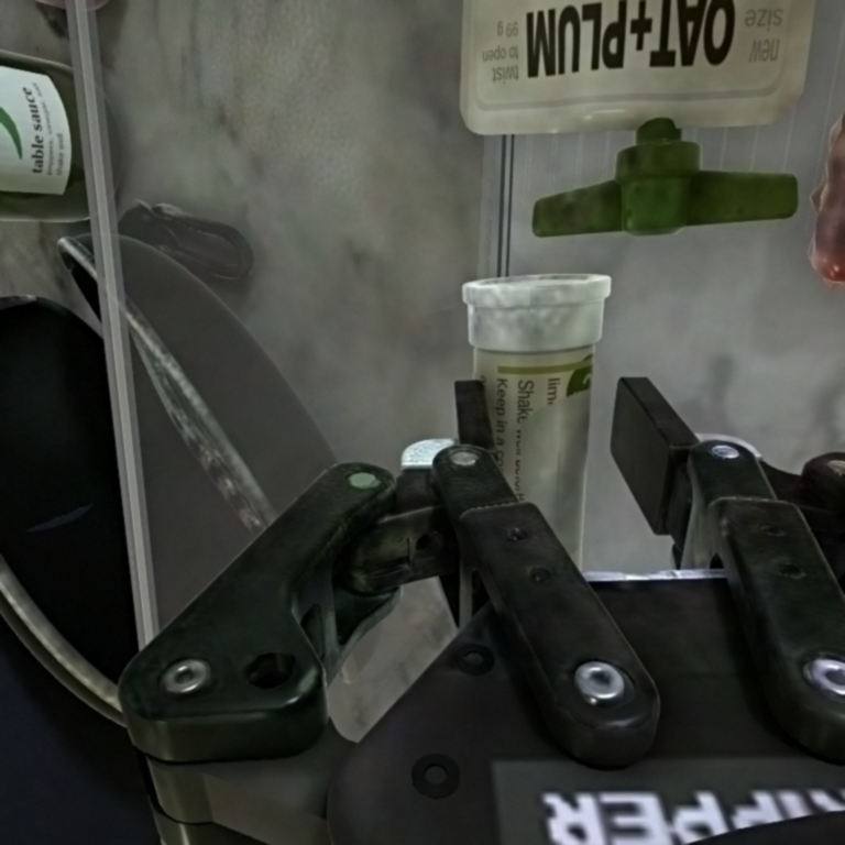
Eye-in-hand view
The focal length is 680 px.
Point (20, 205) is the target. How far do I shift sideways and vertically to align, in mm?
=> left 155 and up 41
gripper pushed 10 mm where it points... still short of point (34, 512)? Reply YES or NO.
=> YES
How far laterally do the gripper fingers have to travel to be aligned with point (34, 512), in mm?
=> left 156
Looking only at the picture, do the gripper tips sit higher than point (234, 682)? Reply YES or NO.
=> YES
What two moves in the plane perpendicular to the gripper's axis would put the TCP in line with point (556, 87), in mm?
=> left 2 and up 74
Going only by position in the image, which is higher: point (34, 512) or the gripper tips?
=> the gripper tips
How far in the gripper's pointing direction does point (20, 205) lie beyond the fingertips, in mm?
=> 67
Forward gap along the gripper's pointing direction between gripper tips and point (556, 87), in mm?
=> 9
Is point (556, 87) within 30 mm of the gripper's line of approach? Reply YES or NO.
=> NO
